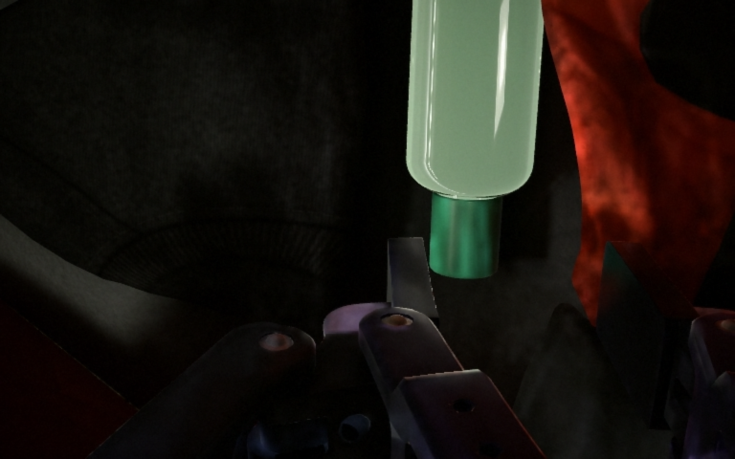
Compute the depth of the spot at pixel column 673, row 15 in camera coordinates.
a: 20 cm b: 9 cm
Answer:
a
The spot at pixel column 275, row 316 closer than 37 cm to the lens?
a: No b: Yes
Answer:
b
Which is the more faraway one, the spot at pixel column 12, row 111 or the spot at pixel column 415, row 263?
a: the spot at pixel column 415, row 263 b: the spot at pixel column 12, row 111
Answer:
b
How far is the spot at pixel column 6, row 236 to the spot at pixel column 415, row 263?
a: 23 cm b: 36 cm c: 56 cm
Answer:
a
Is the spot at pixel column 6, row 236 less than 80 cm from the camera?
a: Yes b: No
Answer:
a
Is it the spot at pixel column 62, row 425 or the spot at pixel column 359, row 73 that's farther from the camera?
a: the spot at pixel column 359, row 73 b: the spot at pixel column 62, row 425
Answer:
b
